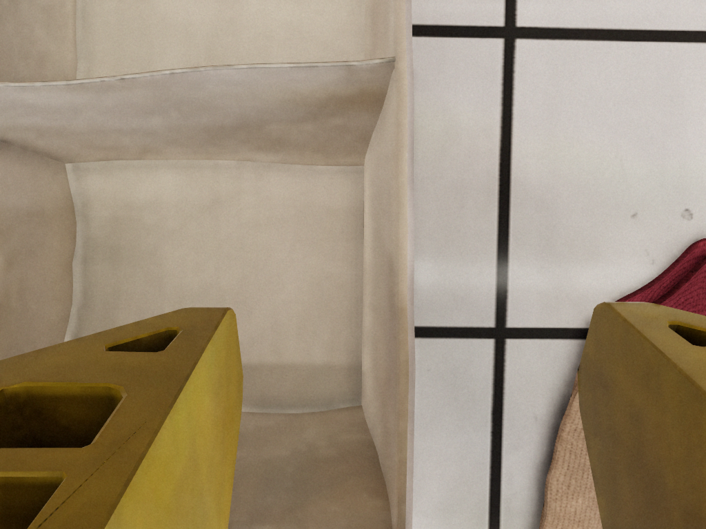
How far away from the viewer does the surface at (441, 168) sit?
Answer:
From where the picture was taken, the surface at (441, 168) is about 25.1 centimetres away.
Of the surface at (120, 158) and the surface at (662, 297), is the latter farther from the camera? Return a boolean.
Answer:
true
Range to the beige sock @ (667, 276)?
Answer:
Looking through the camera, the beige sock @ (667, 276) is about 25.2 centimetres away.
between the surface at (630, 452) and the surface at (234, 211) which is further from camera
Answer:
Comparing how far the surface at (630, 452) and the surface at (234, 211) are from the camera, the farther is the surface at (234, 211).
Depth of the surface at (424, 116) from the viewer?
Answer:
Looking through the camera, the surface at (424, 116) is about 25.0 centimetres away.
Estimate the distance between the camera and the surface at (290, 301).
Answer:
From the lens, the surface at (290, 301) is about 19.6 centimetres away.
